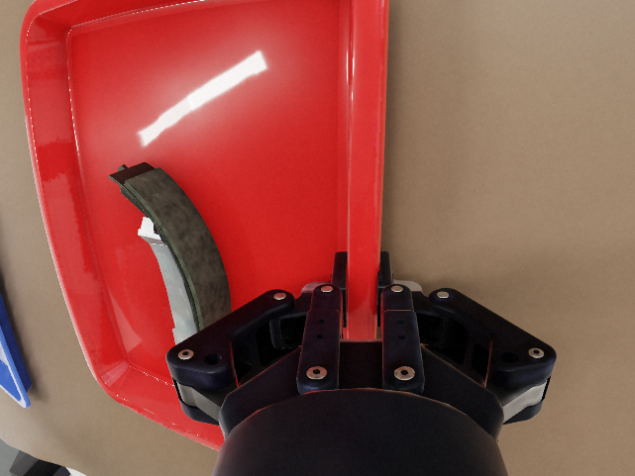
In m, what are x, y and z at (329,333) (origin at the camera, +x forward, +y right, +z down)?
(0.139, 0.004, 0.031)

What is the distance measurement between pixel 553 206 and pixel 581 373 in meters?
0.101

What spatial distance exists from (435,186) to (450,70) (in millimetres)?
55

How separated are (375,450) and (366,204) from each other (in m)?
0.117

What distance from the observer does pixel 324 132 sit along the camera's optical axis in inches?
7.99

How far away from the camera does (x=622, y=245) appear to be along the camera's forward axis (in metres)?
0.170

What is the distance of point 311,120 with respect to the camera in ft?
0.667

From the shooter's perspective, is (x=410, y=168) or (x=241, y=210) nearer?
(x=410, y=168)

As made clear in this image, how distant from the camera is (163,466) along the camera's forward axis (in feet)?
1.436

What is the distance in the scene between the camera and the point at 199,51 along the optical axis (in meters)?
0.214

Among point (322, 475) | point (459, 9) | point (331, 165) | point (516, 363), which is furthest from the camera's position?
point (331, 165)

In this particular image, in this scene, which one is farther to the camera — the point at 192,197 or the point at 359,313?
the point at 192,197

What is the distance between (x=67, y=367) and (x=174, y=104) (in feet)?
1.237

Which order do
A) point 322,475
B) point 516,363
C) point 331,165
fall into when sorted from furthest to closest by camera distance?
point 331,165 > point 516,363 > point 322,475

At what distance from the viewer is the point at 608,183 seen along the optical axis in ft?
0.535

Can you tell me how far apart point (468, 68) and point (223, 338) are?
0.148 m

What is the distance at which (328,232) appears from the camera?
22.3cm

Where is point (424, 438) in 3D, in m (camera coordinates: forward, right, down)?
(0.074, 0.019, 0.038)

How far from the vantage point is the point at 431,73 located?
0.179 metres

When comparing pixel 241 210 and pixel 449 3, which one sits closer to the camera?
pixel 449 3

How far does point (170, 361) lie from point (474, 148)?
152 millimetres

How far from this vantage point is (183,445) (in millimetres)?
393

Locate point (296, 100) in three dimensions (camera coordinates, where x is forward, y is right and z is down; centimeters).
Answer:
(20.2, -1.1, -6.6)
